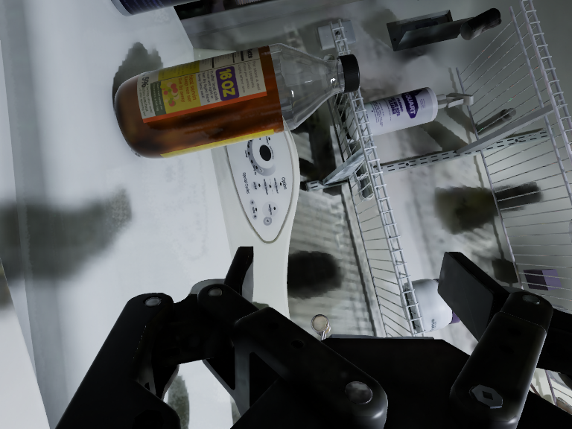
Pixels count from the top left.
When the white bottle near (426, 111) and the point at (555, 51) are compared by distance to the camera, the closer is the white bottle near (426, 111).
Seen from the camera, the point at (462, 360) lies at a depth of three inches.
In the real scene, the white bottle near (426, 111) and the point at (350, 307) are separated by twenty-one inches, point to point.
Along the viewing axis, the point at (350, 307) lies beyond the point at (109, 208) by twenty-nine inches.
A straight line from the point at (372, 9) to the point at (555, 51) would be twenty-two inches long.
The offset in depth of the point at (372, 9) relative to the point at (69, 111) is thirty-three inches.
The depth of the point at (433, 214) is thirty-eight inches.
